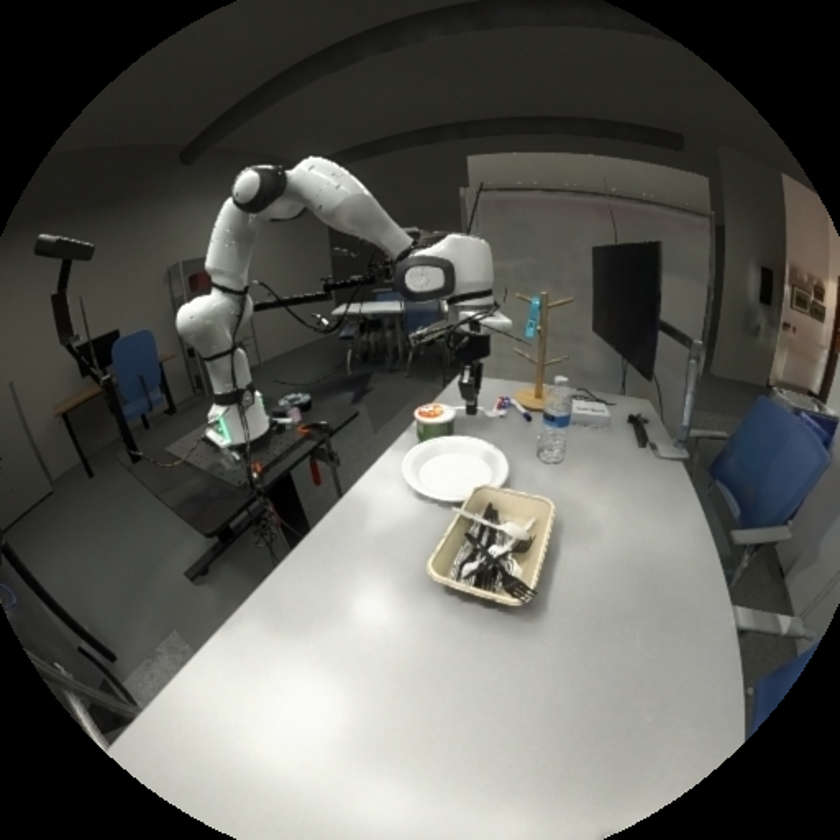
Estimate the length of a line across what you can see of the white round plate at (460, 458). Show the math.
Physical span ≈ 21.8 cm
Edge pixels: (402, 469), (508, 469)
Apparent span = 508 - 402 = 106 px
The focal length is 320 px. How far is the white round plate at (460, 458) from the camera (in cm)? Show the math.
Distance from the camera = focal length · physical span / apparent span = 320 · 21.8 / 106 = 65.8 cm
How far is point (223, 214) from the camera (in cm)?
49.4
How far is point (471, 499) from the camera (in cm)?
53.2
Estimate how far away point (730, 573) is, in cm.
53.4
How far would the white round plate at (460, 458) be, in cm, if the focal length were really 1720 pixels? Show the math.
Distance from the camera = focal length · physical span / apparent span = 1720 · 21.8 / 106 = 353.7 cm
